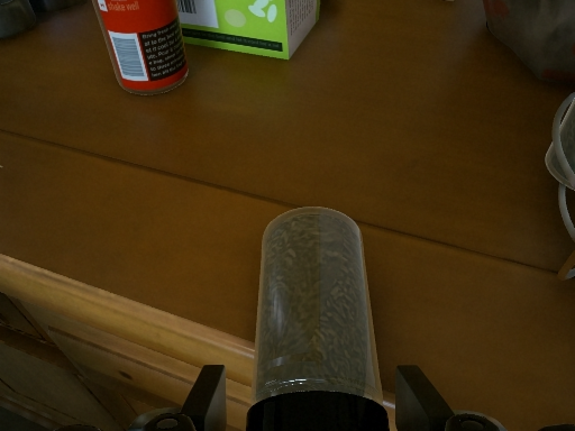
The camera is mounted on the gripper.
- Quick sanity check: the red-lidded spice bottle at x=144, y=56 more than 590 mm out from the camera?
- No.
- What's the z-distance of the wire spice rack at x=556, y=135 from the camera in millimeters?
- Approximately 198 mm.
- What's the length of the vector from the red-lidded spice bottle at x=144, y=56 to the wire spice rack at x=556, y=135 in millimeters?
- Approximately 248 mm.
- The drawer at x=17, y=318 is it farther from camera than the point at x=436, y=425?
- Yes.
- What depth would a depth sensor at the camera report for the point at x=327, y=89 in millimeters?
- Approximately 319 mm.
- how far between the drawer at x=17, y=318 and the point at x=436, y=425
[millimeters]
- Approximately 462 mm.
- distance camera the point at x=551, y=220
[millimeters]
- Approximately 228 mm.
